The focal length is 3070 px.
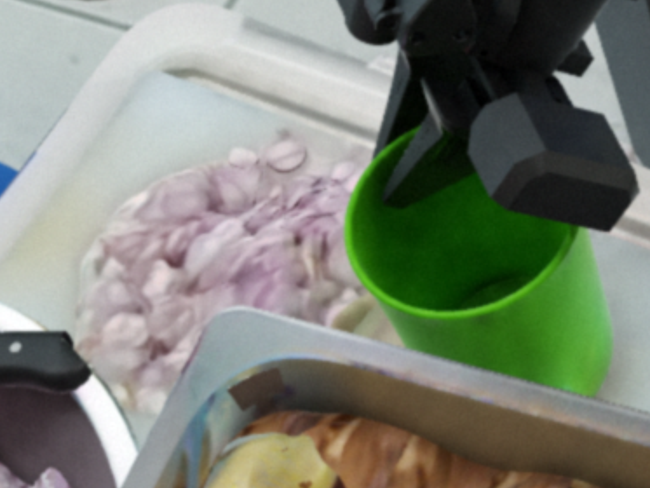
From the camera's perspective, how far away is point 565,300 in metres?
1.24

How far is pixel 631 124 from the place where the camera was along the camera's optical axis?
2129 millimetres

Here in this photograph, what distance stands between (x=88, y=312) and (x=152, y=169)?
86 millimetres

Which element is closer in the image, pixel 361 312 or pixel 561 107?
pixel 561 107

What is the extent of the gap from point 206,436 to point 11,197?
48.0cm

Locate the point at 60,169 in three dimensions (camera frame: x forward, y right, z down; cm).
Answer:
(147.8, -12.8, -3.6)

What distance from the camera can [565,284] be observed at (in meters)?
1.23

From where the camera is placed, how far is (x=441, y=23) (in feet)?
3.78

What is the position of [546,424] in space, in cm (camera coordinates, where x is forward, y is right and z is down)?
(97.6, 7.0, 5.7)

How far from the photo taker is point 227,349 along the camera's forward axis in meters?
1.02

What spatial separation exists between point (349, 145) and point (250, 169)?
48 millimetres

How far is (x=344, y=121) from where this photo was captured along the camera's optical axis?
4.782 ft

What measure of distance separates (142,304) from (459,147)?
0.21 metres

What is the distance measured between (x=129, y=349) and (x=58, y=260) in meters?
0.08

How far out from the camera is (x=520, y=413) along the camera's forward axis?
979 millimetres

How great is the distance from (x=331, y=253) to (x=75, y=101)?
0.19 metres

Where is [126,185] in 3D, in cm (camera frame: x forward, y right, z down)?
(144.5, -9.4, -2.8)

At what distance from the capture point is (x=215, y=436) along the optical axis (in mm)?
1021

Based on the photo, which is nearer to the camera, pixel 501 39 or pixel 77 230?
pixel 501 39

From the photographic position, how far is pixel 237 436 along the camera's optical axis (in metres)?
1.02
